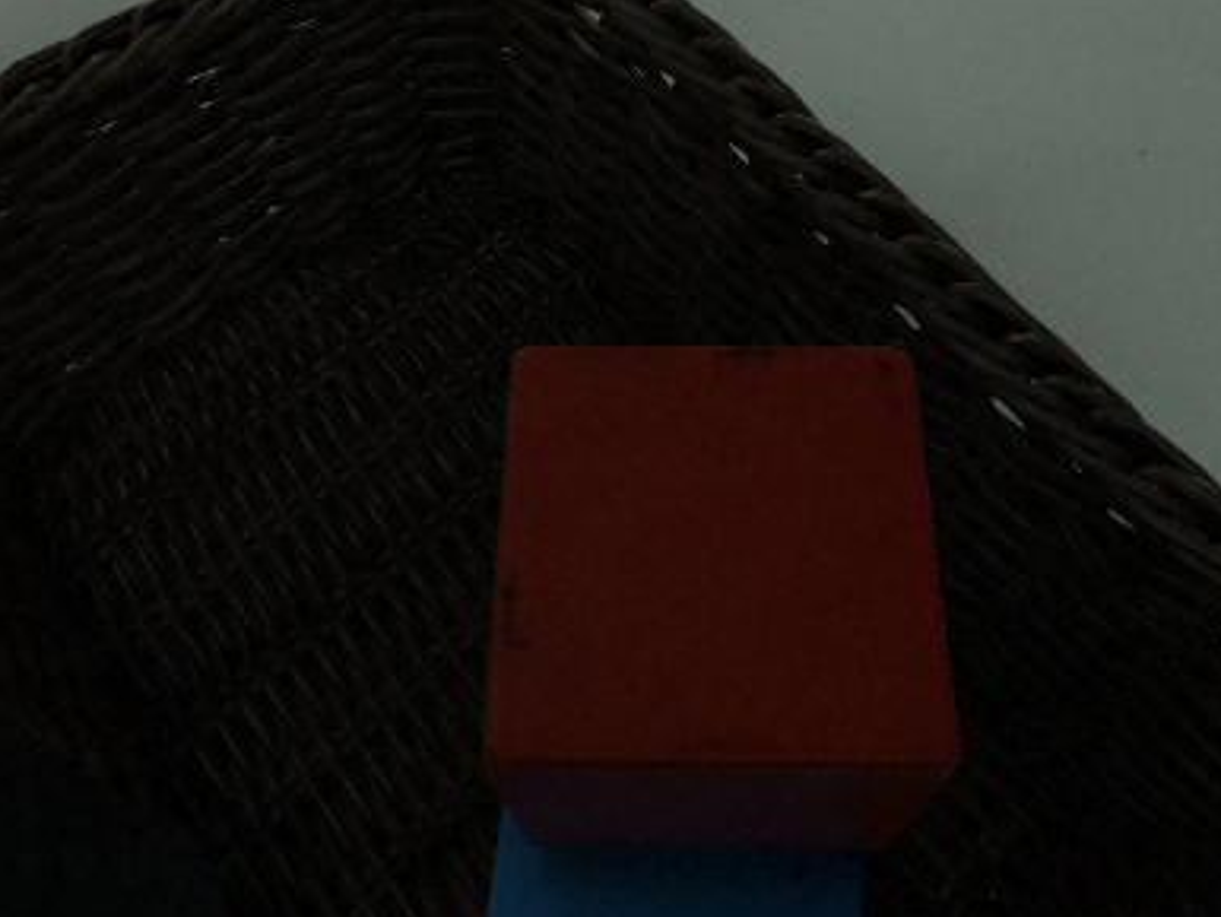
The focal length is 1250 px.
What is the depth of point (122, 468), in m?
0.264
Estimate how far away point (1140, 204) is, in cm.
34.8
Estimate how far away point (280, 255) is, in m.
0.287
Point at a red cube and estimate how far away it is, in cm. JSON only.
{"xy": [718, 645], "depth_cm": 13.6}
